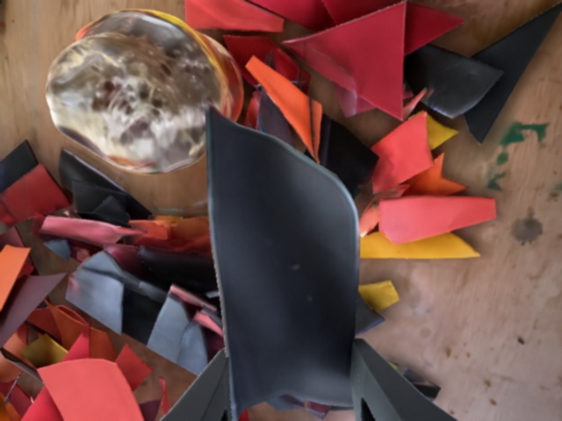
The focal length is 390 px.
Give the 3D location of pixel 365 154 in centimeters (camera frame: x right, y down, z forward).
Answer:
(5.1, -3.4, 23.4)

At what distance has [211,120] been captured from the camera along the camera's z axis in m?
0.080

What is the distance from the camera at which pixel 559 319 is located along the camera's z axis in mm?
252

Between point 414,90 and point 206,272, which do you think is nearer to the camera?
point 414,90

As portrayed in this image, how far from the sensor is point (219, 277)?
0.095 meters

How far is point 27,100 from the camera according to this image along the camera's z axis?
0.267m

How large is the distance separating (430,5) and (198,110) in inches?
5.77

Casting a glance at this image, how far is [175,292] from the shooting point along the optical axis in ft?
0.771

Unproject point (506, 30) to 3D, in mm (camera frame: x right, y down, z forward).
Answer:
(121, -97, 208)

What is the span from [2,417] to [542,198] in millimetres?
393

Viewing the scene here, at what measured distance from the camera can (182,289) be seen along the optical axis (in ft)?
0.769

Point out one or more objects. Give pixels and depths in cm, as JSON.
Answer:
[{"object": "large red scrap", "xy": [373, 60], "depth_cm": 20.8}, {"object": "tapered salmon scrap", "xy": [421, 220], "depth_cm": 24.1}, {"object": "long black scrap", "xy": [268, 267], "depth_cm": 9.2}]

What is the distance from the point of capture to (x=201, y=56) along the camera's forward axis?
0.153 metres

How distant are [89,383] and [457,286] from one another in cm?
25.2

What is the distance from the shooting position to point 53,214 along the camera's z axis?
0.292 meters

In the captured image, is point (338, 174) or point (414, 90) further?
point (338, 174)

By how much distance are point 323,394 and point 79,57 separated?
131 millimetres

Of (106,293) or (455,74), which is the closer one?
(455,74)
